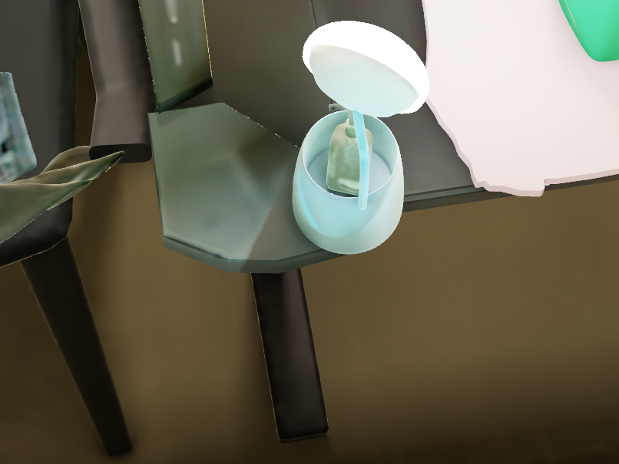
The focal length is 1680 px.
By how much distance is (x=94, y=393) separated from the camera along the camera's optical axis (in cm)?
171.5

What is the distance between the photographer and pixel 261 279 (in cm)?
187.3

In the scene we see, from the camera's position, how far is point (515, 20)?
3.878ft

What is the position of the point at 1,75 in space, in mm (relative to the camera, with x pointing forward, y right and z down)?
(1369, -248, -126)

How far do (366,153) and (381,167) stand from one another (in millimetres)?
137

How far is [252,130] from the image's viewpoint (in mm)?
1157

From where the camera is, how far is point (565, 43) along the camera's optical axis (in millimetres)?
1177

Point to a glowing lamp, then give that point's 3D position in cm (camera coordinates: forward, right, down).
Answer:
[355, 63], at (90.2, 2.4, -9.0)

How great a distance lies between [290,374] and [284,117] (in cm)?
71.0

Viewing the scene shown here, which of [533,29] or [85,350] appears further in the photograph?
[85,350]

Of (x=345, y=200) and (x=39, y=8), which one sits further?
(x=39, y=8)

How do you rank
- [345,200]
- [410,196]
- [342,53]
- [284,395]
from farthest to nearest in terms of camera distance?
[284,395]
[410,196]
[345,200]
[342,53]

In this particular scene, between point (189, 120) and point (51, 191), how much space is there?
10.7 centimetres

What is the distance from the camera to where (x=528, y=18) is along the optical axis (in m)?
1.183

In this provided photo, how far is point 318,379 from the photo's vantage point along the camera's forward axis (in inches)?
72.20

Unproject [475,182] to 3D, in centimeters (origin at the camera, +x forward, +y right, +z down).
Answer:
(114.1, 11.3, -3.4)

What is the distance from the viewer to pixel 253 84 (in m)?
1.173

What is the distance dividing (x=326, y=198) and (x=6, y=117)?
15.63 inches
